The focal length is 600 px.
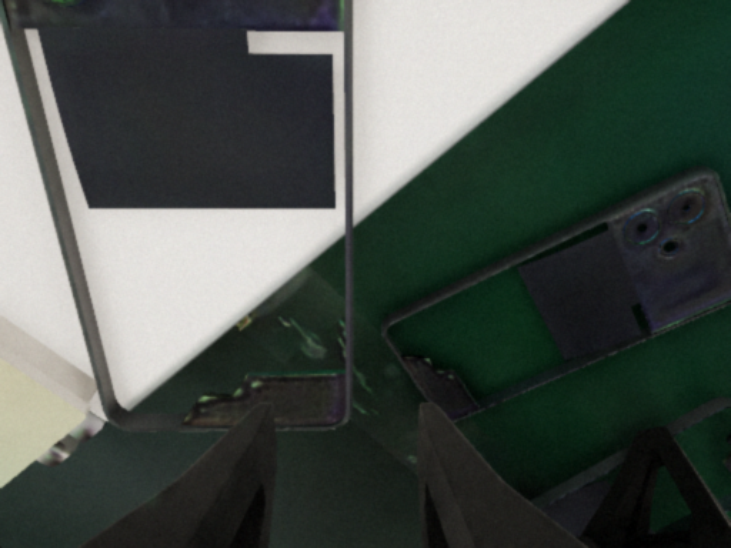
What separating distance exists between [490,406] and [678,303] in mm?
107

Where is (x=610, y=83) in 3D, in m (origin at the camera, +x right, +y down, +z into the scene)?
(0.101, -0.079, 0.249)

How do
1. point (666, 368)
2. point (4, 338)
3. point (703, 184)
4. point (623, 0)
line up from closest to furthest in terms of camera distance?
point (623, 0), point (4, 338), point (703, 184), point (666, 368)

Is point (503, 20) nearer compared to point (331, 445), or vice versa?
point (503, 20)

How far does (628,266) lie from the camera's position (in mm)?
283

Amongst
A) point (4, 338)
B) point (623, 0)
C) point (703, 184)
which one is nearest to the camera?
point (623, 0)

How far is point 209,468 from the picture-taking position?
0.274ft

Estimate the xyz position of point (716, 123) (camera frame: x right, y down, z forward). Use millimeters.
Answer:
(150, -65, 258)

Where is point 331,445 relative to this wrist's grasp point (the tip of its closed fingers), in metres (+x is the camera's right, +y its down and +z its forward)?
(-0.016, 0.069, 0.229)

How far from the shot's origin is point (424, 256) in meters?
0.286

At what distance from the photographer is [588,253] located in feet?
0.918

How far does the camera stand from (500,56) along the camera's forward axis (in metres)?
0.144

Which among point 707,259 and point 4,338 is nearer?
point 4,338

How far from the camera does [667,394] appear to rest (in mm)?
332

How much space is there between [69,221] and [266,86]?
0.216 feet

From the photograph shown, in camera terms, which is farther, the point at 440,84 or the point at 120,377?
the point at 120,377

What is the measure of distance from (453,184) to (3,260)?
17.7 cm

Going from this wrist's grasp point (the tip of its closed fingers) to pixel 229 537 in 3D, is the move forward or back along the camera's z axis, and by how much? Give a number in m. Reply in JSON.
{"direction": "back", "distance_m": 0.035}

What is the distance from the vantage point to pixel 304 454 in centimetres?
34.8

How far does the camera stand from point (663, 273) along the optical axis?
28.6cm

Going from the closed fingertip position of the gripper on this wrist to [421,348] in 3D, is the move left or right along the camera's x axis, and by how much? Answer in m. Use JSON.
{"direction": "right", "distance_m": 0.033}

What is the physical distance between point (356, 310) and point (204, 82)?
0.177 meters

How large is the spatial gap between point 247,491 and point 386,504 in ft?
0.990

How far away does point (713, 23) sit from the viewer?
23.8 centimetres

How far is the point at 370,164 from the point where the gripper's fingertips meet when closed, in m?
0.071

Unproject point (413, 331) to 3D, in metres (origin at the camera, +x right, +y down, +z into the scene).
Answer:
(0.024, 0.030, 0.308)

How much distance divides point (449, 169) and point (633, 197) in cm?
8.4
